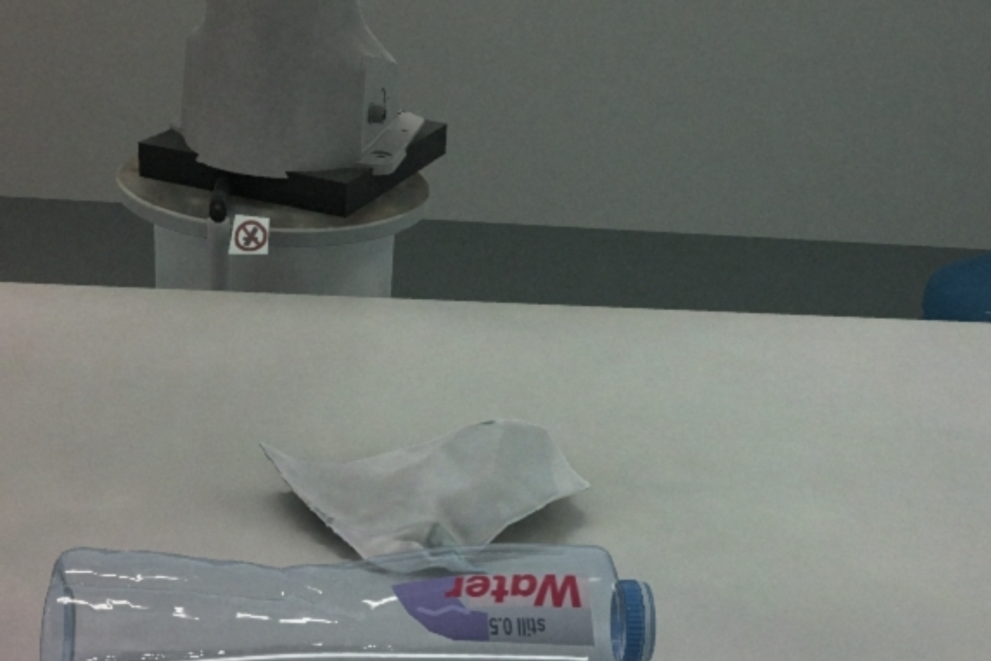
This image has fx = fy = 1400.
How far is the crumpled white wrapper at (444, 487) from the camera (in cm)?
63.1
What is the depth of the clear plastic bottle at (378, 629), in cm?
47.9
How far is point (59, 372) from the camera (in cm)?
73.7
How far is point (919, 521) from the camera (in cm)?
70.7
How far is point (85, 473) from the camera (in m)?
0.65
